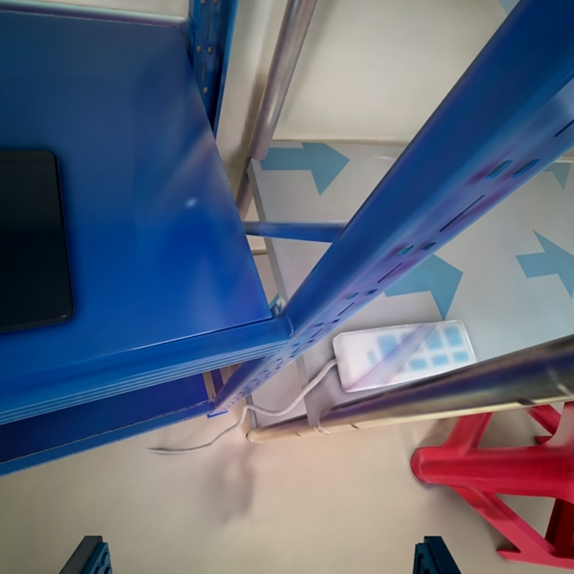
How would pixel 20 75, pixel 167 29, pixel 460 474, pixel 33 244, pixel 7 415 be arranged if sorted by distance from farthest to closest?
1. pixel 460 474
2. pixel 167 29
3. pixel 20 75
4. pixel 33 244
5. pixel 7 415

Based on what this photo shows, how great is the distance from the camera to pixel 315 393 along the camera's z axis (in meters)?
0.501

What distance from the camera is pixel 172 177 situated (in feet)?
1.112

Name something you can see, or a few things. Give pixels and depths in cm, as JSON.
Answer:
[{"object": "red plastic stool", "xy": [491, 473], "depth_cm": 81.9}, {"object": "white power strip", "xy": [422, 352], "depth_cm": 54.1}]

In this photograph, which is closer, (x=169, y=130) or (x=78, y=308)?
(x=78, y=308)

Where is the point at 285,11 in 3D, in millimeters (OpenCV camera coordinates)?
(-2, -333, 441)

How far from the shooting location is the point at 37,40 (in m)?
0.359

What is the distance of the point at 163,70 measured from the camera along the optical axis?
1.282 feet

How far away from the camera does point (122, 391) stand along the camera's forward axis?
0.294 metres

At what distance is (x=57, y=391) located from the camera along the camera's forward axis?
244mm

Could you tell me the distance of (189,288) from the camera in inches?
11.82

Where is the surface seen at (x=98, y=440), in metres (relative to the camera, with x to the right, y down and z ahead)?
(-0.367, 0.299, 0.709)

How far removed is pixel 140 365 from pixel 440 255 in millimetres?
587

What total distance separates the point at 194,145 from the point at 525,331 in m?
0.651

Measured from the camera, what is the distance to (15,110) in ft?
1.051

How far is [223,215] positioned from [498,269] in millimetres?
607

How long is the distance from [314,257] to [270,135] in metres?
0.213

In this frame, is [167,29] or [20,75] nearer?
[20,75]
